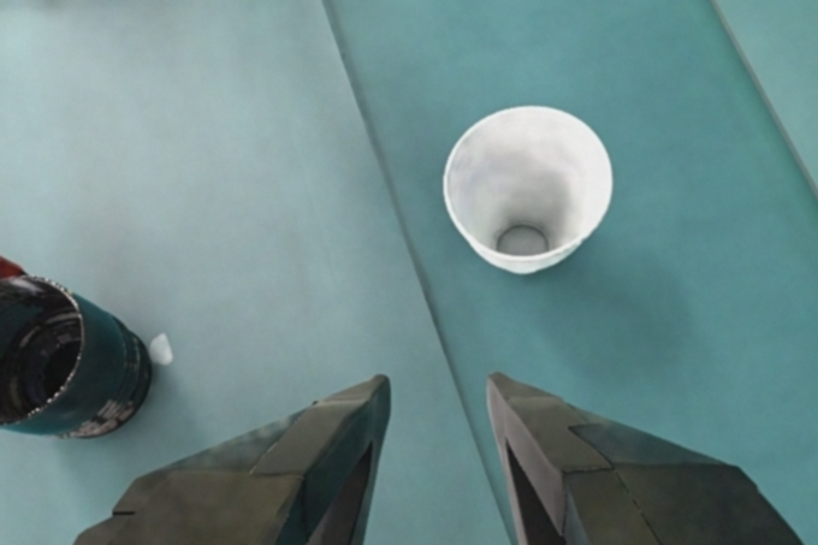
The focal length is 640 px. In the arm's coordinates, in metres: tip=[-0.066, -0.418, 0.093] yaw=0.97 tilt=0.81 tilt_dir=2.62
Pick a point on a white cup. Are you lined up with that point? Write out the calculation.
White cup: pixel (535, 199)
Where the gripper would land if lowered vertically: (471, 465)
Gap right in the picture ≈ 0.041 m
Gap up in the picture ≈ 0.144 m
Picture right, in the arm's axes = (cos(yaw), sin(yaw)) = (cos(0.97), sin(0.97)) = (0.565, 0.825)
Picture up, in the arm's axes = (-sin(yaw), cos(yaw)) = (-0.825, 0.565)
Move = gap right × picture right + gap up × picture up = 0.041 × (0.565, 0.825) + 0.144 × (-0.825, 0.565) = (-0.096, 0.115) m
New position = tip + move = (-0.066, -0.418) + (-0.096, 0.115) = (-0.162, -0.303) m
Distance to move = √((-0.096)² + 0.115²) = 0.150 m
Lined up (within 0.02 m)? 0.150 ≥ 0.02, so no
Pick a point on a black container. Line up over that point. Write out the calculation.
Black container: pixel (52, 312)
Where the gripper would land if lowered vertically: (471, 465)
Gap right in the picture ≈ -0.223 m
Gap up in the picture ≈ 0.085 m
Picture right, in the arm's axes = (cos(yaw), sin(yaw)) = (cos(0.97), sin(0.97)) = (0.565, 0.825)
Picture up, in the arm's axes = (-sin(yaw), cos(yaw)) = (-0.825, 0.565)
Move = gap right × picture right + gap up × picture up = -0.223 × (0.565, 0.825) + 0.085 × (-0.825, 0.565) = (-0.196, -0.136) m
New position = tip + move = (-0.066, -0.418) + (-0.196, -0.136) = (-0.262, -0.554) m
Distance to move = √((-0.196)² + (-0.136)²) = 0.239 m
Lined up before moving (within 0.02 m)? 0.239 ≥ 0.02, so no
